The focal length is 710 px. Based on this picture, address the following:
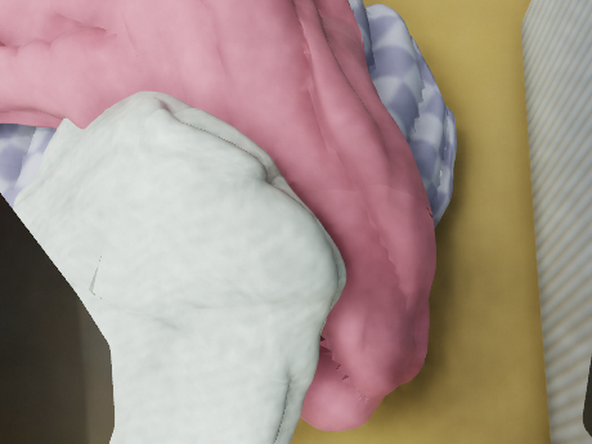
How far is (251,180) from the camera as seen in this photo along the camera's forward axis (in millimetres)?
209

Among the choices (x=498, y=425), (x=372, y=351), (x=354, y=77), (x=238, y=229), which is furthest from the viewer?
(x=498, y=425)

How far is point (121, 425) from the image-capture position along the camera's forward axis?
211 millimetres

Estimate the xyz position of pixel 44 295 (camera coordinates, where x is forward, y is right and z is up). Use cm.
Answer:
(6.2, -2.2, -0.7)

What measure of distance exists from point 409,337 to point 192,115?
104 millimetres

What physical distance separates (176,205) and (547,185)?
16.2 centimetres

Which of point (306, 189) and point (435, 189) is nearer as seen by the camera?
point (306, 189)

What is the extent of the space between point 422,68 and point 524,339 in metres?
0.120

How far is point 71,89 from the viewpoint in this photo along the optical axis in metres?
0.245

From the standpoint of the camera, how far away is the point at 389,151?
0.781ft

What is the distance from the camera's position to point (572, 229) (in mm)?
265

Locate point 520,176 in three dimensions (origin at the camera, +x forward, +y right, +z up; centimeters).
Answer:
(32.3, 9.9, 2.0)

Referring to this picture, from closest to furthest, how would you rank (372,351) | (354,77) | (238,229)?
(238,229) < (372,351) < (354,77)

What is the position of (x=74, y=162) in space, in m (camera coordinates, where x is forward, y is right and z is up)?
(0.234, -0.074, 0.020)

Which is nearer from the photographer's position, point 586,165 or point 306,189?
point 306,189

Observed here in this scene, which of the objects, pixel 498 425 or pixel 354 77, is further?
pixel 498 425

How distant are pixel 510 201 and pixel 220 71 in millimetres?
148

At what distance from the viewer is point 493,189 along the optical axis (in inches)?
12.58

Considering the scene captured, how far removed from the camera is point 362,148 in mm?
227

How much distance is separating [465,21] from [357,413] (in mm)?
212

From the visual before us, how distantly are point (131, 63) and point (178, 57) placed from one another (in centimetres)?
1.8

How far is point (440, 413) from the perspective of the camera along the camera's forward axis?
0.914 feet

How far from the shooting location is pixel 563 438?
26.2 cm
